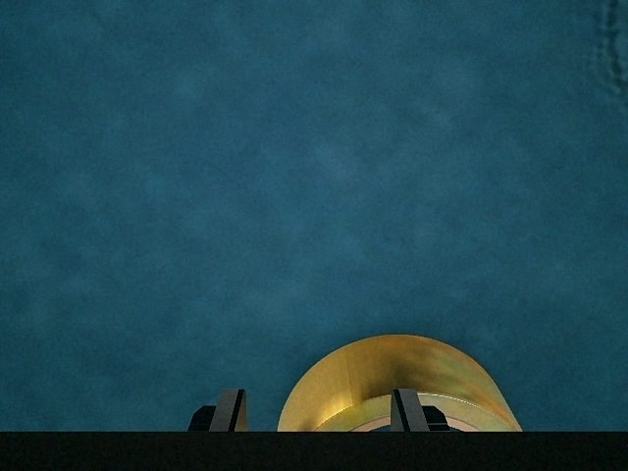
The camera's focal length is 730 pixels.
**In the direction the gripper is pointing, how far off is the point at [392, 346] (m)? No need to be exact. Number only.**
0.07

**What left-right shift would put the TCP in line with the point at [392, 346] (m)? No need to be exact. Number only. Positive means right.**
0.03

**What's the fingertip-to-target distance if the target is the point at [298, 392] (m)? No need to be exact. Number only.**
0.08

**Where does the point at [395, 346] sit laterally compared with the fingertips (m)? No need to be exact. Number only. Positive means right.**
0.03

